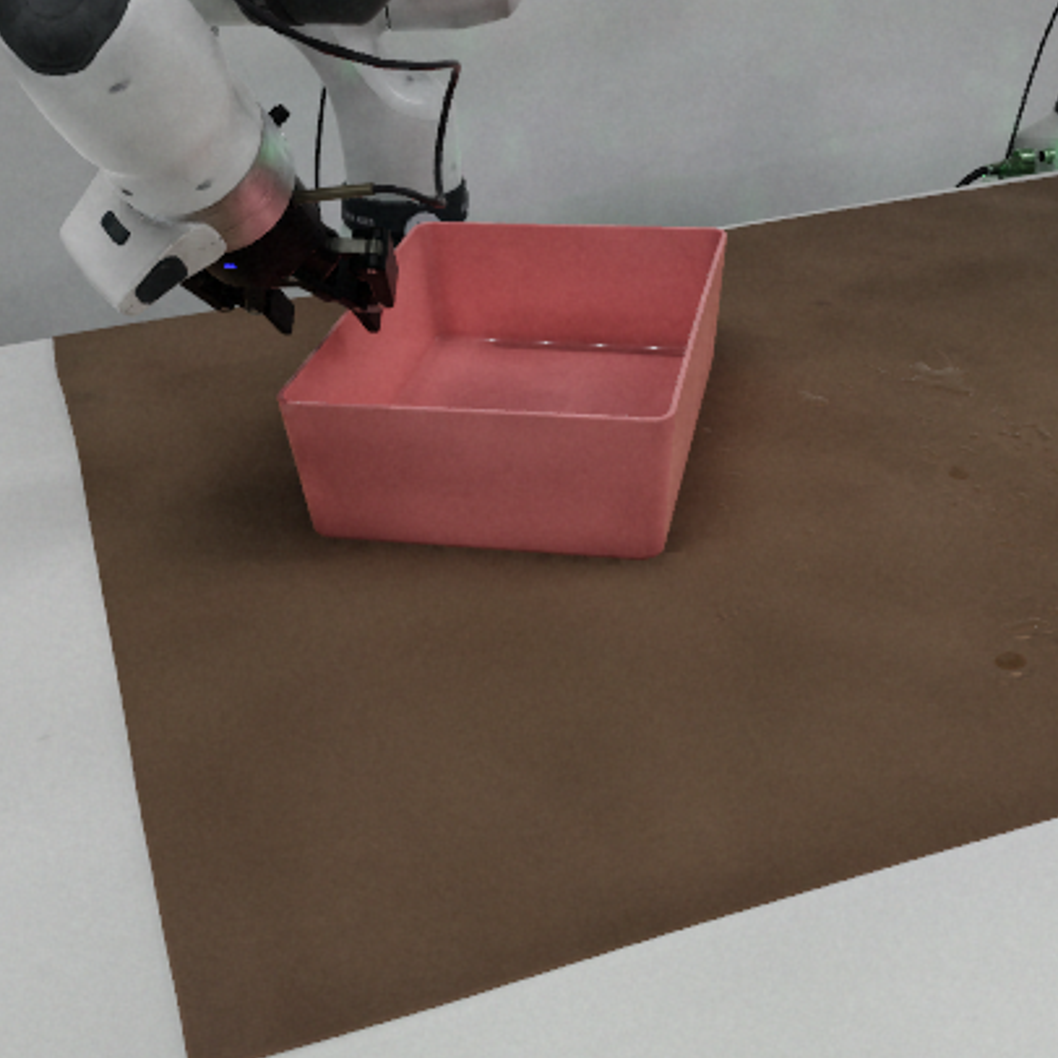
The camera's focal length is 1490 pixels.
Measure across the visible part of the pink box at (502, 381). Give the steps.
Physical span ≈ 26.1 cm
Edge pixels: (299, 366), (703, 396)
Apparent span = √((703 − 299)² + (396 − 366)²) = 405 px
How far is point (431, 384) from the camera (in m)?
1.12
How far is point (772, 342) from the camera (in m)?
1.17
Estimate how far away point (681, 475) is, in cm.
98.0
